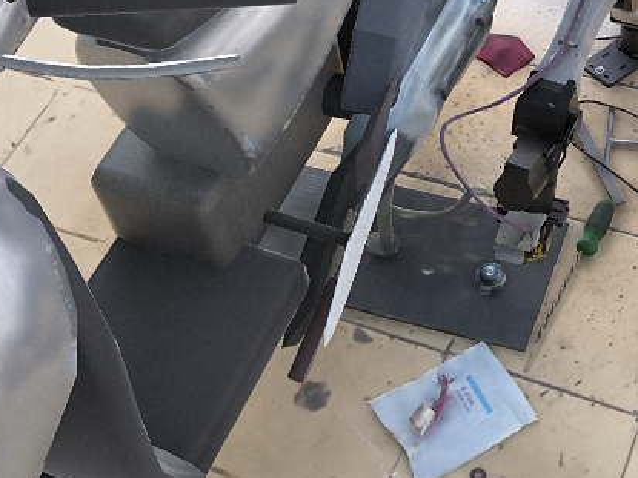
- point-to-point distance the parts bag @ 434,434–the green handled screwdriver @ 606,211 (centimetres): 45
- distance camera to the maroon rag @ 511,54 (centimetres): 205
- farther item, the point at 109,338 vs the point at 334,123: point at 334,123
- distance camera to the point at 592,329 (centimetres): 172
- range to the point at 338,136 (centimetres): 202
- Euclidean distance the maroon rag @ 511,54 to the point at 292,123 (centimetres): 64
